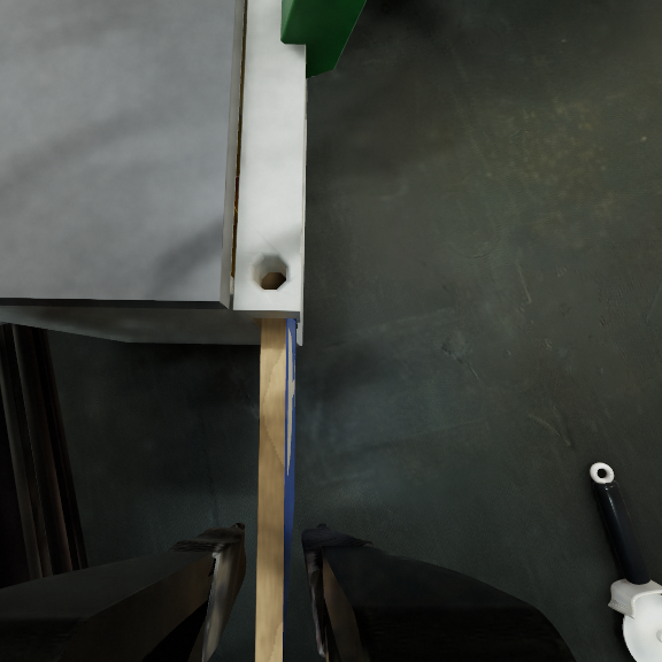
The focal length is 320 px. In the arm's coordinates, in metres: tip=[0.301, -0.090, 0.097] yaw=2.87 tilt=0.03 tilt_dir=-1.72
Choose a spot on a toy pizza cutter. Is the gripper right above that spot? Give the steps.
Toy pizza cutter: pixel (640, 599)
Going straight down, the gripper lands at: (286, 474)
Gap right in the picture ≈ 0.209 m
Gap up in the picture ≈ -0.080 m
Picture right, in the arm's axes = (cos(yaw), sin(yaw)) = (cos(2.87), sin(2.87)) = (-0.963, 0.268)
Picture up, in the arm's axes = (-sin(yaw), cos(yaw)) = (-0.268, -0.963)
Move = gap right · picture right + gap up · picture up = 0.209 · (-0.963, 0.268) + (-0.080) · (-0.268, -0.963) = (-0.180, 0.133) m
New position = tip + move = (0.301, -0.090) + (-0.180, 0.133) = (0.121, 0.043) m
Distance to move = √((-0.180)² + 0.133²) = 0.224 m
Lined up (within 0.02 m)? 0.224 ≥ 0.02, so no
